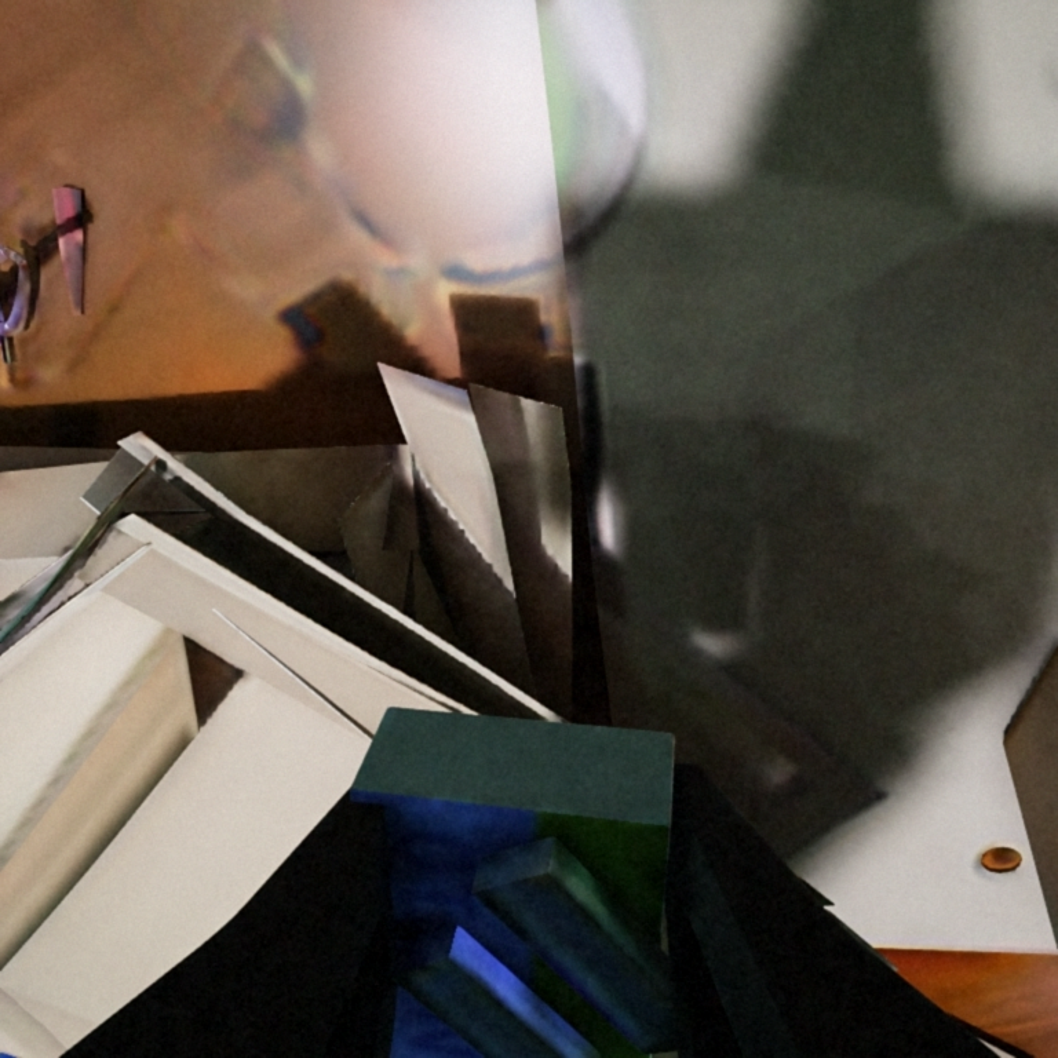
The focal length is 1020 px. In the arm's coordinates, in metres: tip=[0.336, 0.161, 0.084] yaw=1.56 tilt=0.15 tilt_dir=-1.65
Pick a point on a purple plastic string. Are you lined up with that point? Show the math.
Purple plastic string: pixel (13, 321)
Going straight down, the gripper lands at: (634, 359)
Error right in the image ≈ -0.153 m
Error up in the image ≈ 0.002 m
Image right, in the arm's axes = (cos(yaw), sin(yaw)) = (cos(1.56), sin(1.56)) = (0.011, 1.000)
Image up, in the arm's axes = (-sin(yaw), cos(yaw)) = (-1.000, 0.011)
Move = error right * image right + error up * image up = -0.153 * (0.011, 1.000) + 0.002 * (-1.000, 0.011) = (-0.004, -0.153) m
Target = tip + move = (0.336, 0.161) + (-0.004, -0.153) = (0.332, 0.008) m
Distance to move = sqrt((-0.004)^2 + (-0.153)^2) = 0.153 m
Lined up (within 0.02 m)? 0.153 >= 0.02, so no
